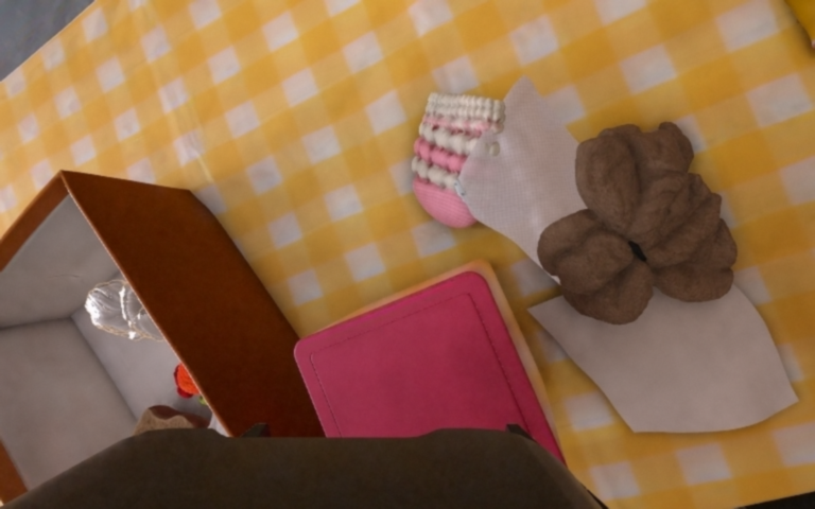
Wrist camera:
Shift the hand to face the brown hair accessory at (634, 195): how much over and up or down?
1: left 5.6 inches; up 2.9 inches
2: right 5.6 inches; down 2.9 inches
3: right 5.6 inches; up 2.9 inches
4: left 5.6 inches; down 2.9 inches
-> 3
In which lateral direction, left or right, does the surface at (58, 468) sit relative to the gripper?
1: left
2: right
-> 1
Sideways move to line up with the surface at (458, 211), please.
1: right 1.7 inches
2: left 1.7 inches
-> 1
